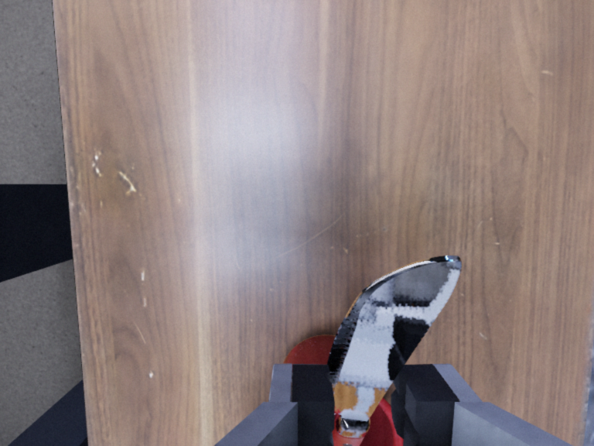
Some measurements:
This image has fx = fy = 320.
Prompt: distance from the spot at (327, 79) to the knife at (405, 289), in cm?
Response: 24.8

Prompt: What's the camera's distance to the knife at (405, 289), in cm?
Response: 5.1

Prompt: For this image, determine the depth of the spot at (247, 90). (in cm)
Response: 26.6

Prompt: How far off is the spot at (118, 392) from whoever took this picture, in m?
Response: 0.299

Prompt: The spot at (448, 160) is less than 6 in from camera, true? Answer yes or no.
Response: no

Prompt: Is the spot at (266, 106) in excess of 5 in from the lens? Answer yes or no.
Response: yes

